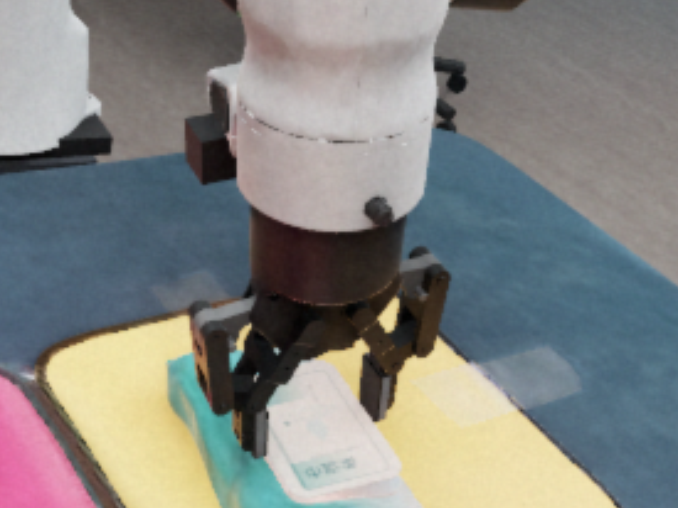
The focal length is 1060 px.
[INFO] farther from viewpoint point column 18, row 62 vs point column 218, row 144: point column 18, row 62
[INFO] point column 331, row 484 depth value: 56 cm
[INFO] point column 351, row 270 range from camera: 49 cm
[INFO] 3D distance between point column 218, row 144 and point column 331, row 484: 19 cm
